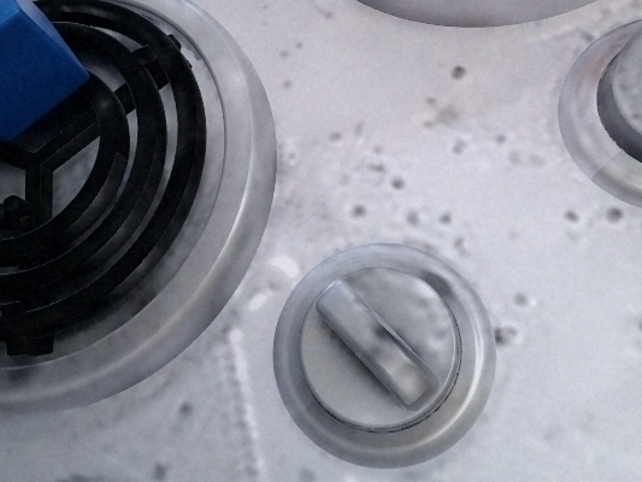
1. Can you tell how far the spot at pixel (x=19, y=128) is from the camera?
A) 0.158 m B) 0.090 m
A
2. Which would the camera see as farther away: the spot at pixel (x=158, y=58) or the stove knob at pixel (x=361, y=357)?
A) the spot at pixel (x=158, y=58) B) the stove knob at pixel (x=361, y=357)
A
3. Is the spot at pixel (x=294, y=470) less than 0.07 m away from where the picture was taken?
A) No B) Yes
A
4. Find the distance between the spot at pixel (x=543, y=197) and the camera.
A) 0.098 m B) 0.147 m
B
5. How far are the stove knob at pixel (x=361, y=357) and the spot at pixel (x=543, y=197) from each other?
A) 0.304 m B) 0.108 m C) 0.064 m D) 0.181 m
C
